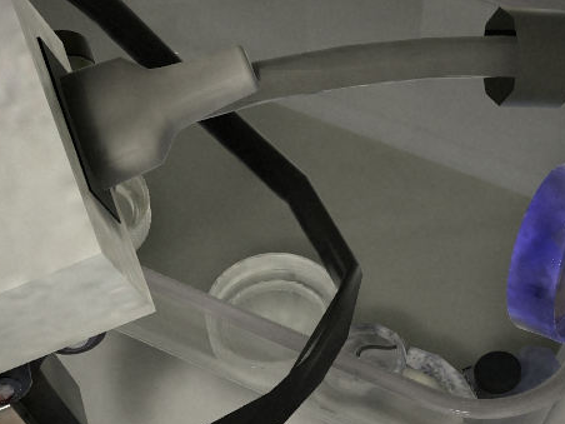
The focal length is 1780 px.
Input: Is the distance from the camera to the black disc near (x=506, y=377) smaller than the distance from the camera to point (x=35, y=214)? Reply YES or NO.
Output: NO
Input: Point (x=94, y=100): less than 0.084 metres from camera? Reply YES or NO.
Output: NO
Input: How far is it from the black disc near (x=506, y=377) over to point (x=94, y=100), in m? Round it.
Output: 0.23
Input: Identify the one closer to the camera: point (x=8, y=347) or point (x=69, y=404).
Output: point (x=8, y=347)
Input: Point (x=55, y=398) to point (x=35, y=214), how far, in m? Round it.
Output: 0.18
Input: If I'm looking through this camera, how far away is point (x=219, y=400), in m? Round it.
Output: 0.41
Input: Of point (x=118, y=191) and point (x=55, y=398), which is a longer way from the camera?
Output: point (x=118, y=191)
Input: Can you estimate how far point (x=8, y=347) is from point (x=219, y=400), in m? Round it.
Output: 0.23
